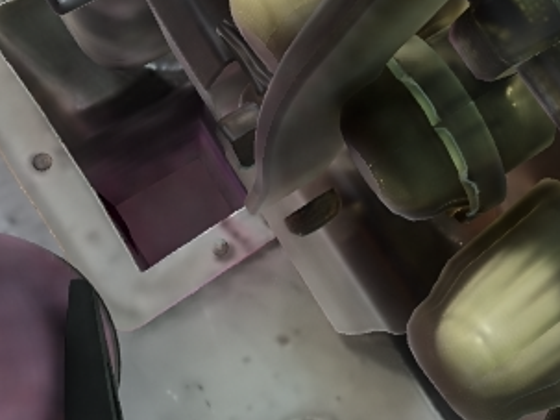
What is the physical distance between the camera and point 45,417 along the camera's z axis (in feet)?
0.45

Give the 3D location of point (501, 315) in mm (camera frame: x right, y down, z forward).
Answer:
(32, 15, 113)

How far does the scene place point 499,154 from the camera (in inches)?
4.53

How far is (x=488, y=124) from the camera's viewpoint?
0.11 m

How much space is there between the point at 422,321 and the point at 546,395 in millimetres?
21

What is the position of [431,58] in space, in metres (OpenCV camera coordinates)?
(0.021, -0.021, 0.111)

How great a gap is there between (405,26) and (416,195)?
3.1 cm

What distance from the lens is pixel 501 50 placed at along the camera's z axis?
0.07 metres

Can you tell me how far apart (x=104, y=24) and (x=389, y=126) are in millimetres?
150

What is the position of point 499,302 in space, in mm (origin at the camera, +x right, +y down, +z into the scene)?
(32, 13, 114)

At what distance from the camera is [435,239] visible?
0.622 ft

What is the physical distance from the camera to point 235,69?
7.68 inches

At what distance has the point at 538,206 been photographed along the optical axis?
0.395ft

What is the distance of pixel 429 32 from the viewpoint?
0.12 m

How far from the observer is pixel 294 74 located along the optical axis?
0.306 feet

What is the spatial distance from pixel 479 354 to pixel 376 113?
0.04 metres
